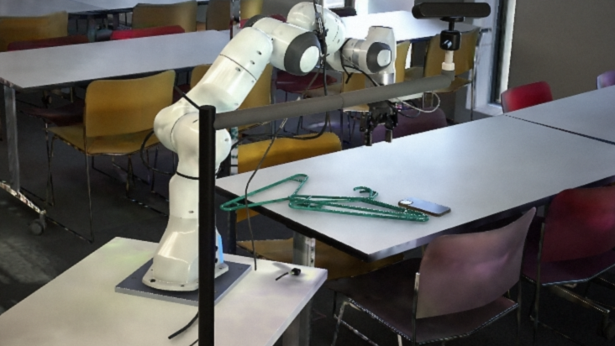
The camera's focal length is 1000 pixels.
> How far from the camera would you say the green hanger seen at <370, 200> is? [metres] Round it. Leave out the unit.
3.0
> I need the depth offset of the spot at pixel <533, 138> relative to the spot at pixel <444, 73>, please. [metres] Round it. Leave out the unit.
1.7
> How far from the camera would you say the dark grey phone seen at <423, 208> is? [metres] Round it. Leave out the unit.
3.0
> From where the camera sits, does the spot at pixel <586, 110> lie nearer than the spot at pixel <429, 247>? (Y/N)
N.
> Nearer to camera: the purple chair seen at <429, 312>, or the spot at pixel <493, 169>?
purple chair seen at <429, 312>
> What's the camera depth reading for the spot at pixel <410, 276>? [metres] Round it. Leave out the unit.
3.3
> How far does the spot at pixel <362, 150> lie from the point of view of this shot? [metres] Round it. Leave out the unit.
3.6
